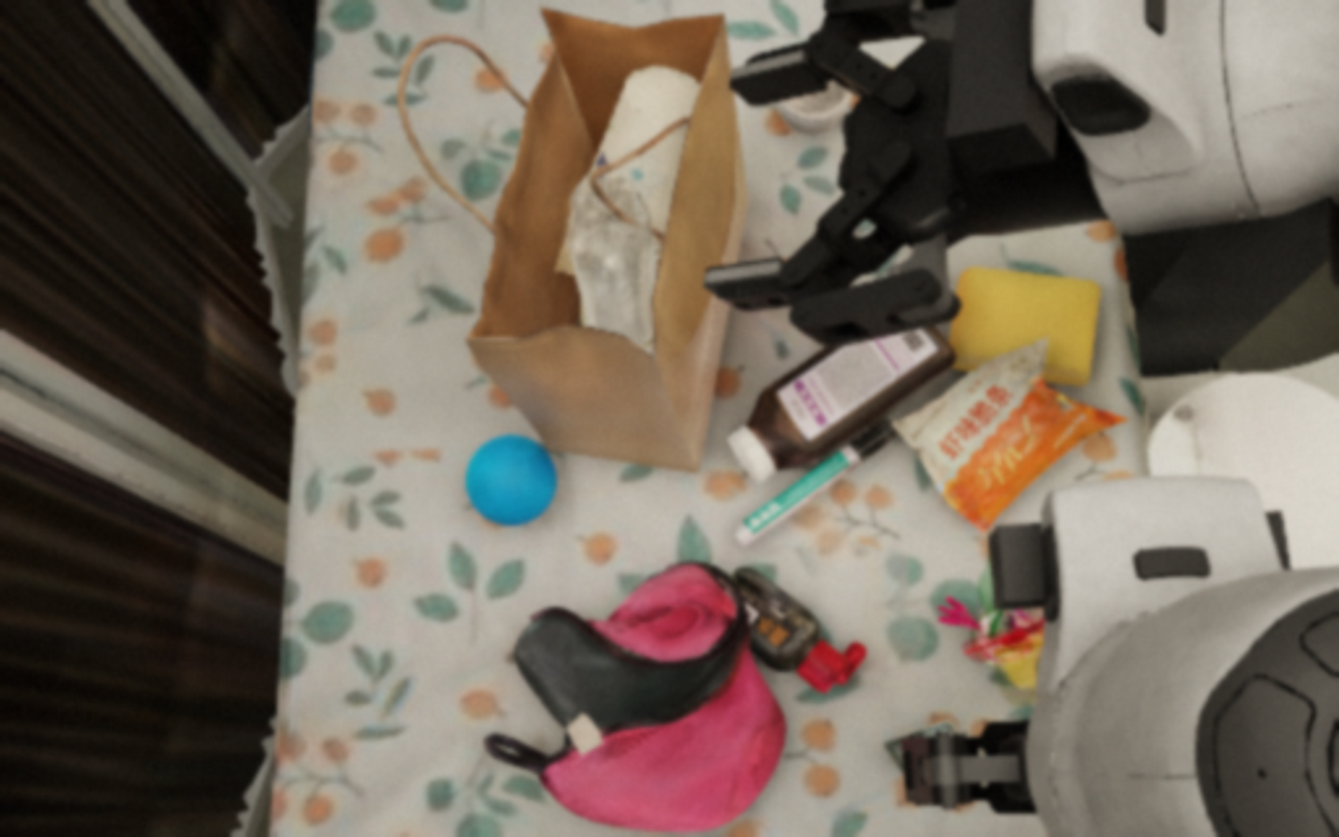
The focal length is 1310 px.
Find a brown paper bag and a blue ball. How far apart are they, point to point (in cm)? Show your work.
Brown paper bag: at (662, 401), depth ~ 76.3 cm
Blue ball: at (506, 487), depth ~ 86.9 cm
Offset across the image ~ 11.8 cm
Depth offset = 86.9 - 76.3 = 10.6 cm
Total distance = sqrt(offset across the image**2 + depth offset**2) = sqrt(11.8**2 + 10.6**2) = 15.9 cm
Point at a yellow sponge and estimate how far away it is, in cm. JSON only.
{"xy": [1039, 304], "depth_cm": 90.5}
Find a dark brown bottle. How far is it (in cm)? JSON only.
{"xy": [866, 383], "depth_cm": 88.9}
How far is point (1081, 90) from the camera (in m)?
0.391
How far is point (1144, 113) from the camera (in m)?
0.396
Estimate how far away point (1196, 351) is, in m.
1.463
